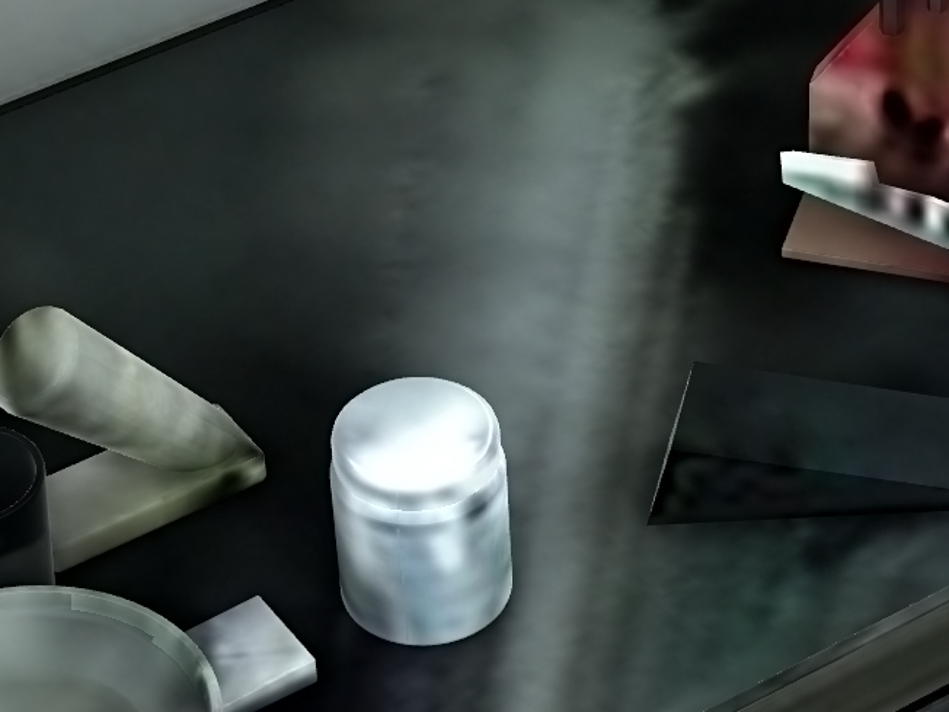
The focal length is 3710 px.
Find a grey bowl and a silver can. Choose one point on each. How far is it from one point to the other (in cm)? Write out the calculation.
Grey bowl: pixel (79, 708), depth ~ 127.0 cm
Silver can: pixel (403, 540), depth ~ 127.1 cm
Gap across the image ~ 12.5 cm
Depth gap = 127.1 - 127.0 = 0.1 cm
Distance = sqrt(gap across the image**2 + depth gap**2) = sqrt(12.5**2 + 0.1**2) = 12.5 cm
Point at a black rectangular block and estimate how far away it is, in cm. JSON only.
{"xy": [930, 457], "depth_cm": 135.0}
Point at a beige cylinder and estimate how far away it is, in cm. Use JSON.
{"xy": [34, 382], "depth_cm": 129.7}
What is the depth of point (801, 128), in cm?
153.2
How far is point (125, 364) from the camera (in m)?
1.318
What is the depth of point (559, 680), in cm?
128.8
